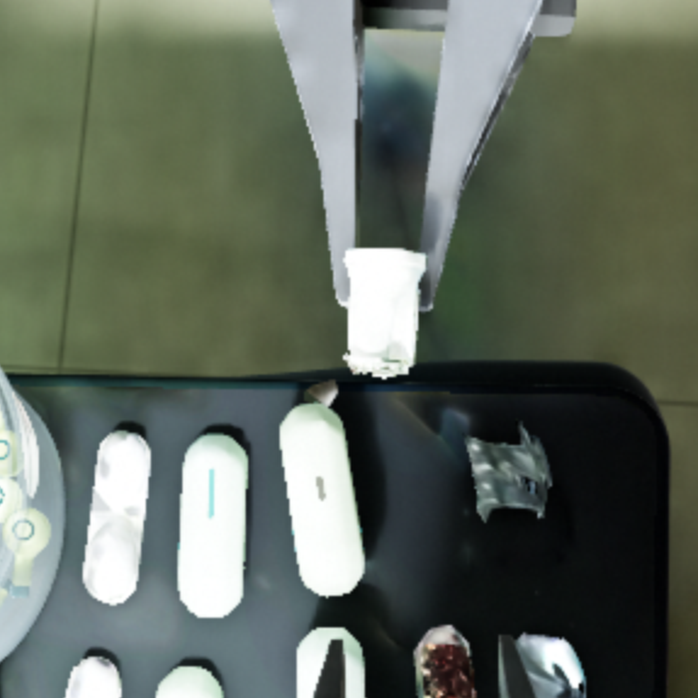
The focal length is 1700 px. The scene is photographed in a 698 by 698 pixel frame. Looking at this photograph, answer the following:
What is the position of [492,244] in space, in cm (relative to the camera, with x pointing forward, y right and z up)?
(86.6, 7.2, 5.3)

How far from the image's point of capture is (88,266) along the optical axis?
86.2cm

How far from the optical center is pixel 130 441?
554 mm

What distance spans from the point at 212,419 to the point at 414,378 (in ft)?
0.229

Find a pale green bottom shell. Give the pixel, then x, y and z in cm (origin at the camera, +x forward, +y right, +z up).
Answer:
[322, 567], at (52.6, -0.8, -6.8)

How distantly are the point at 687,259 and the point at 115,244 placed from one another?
0.948 feet

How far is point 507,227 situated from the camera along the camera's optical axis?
868mm

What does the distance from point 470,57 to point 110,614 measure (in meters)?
0.254

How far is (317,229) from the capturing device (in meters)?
0.868

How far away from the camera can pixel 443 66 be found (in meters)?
0.372

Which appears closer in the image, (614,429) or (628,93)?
(614,429)

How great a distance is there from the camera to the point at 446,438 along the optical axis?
56.4 centimetres

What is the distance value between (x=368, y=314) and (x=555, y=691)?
20.7cm

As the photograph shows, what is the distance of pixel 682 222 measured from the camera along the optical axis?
0.869 m

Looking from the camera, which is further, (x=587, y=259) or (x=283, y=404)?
(x=587, y=259)

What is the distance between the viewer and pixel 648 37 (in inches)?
35.26

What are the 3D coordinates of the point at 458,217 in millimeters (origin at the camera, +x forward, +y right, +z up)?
(870, 55, 67)
